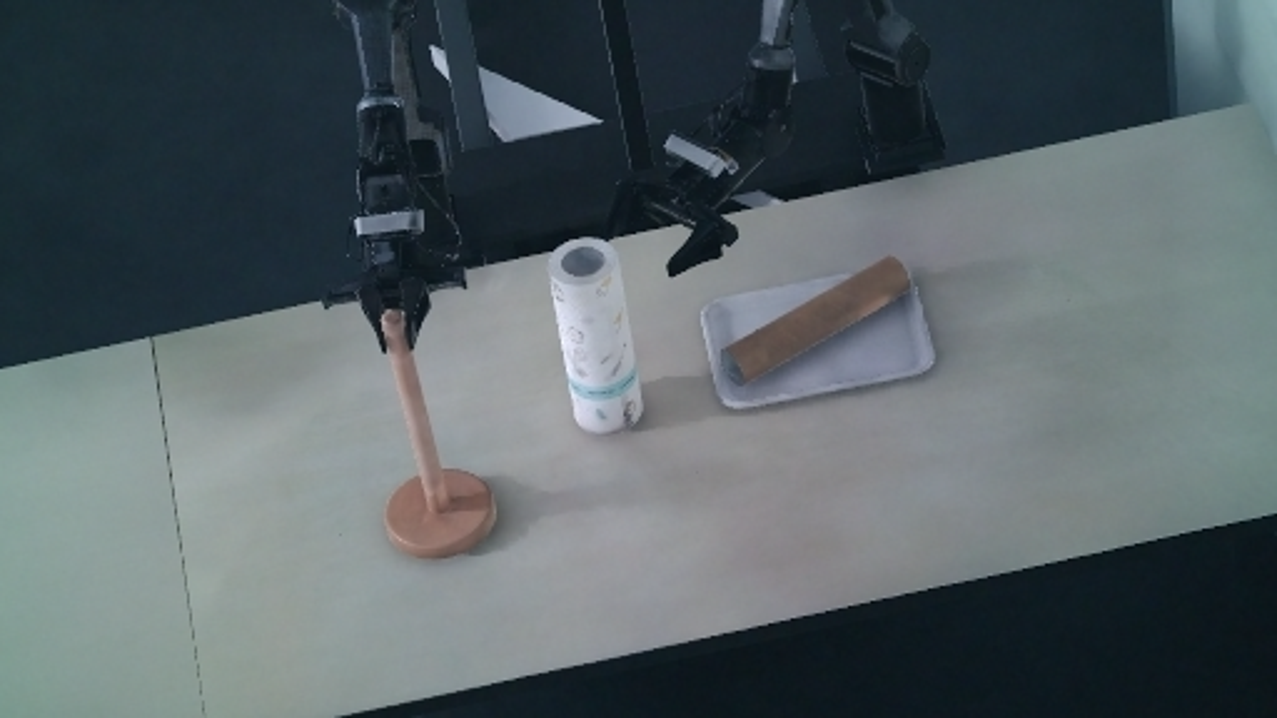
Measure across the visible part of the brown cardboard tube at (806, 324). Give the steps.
Actual span ≈ 24.9 cm
Edges: (726, 371), (904, 269)
Span in the image = √((904 − 726)² + (371 − 269)²) = 205 px
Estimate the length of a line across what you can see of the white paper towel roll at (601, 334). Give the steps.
Actual span ≈ 8.2 cm
Edges: (561, 342), (630, 330)
Span in the image = √((630 − 561)² + (342 − 330)²) = 70 px
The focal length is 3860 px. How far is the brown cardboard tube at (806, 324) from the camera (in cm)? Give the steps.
Depth = focal length × actual span / span in the image = 3860 × 24.9 / 205 = 468.8 cm
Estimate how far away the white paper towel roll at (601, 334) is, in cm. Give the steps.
Depth = focal length × actual span / span in the image = 3860 × 8.2 / 70 = 452.2 cm
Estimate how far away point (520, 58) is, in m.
5.208
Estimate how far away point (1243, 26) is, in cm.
479.1
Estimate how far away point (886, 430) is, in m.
4.511
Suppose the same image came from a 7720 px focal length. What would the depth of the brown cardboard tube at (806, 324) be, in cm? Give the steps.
Depth = focal length × actual span / span in the image = 7720 × 24.9 / 205 = 937.7 cm
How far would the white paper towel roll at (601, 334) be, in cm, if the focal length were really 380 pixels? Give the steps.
Depth = focal length × actual span / span in the image = 380 × 8.2 / 70 = 44.5 cm
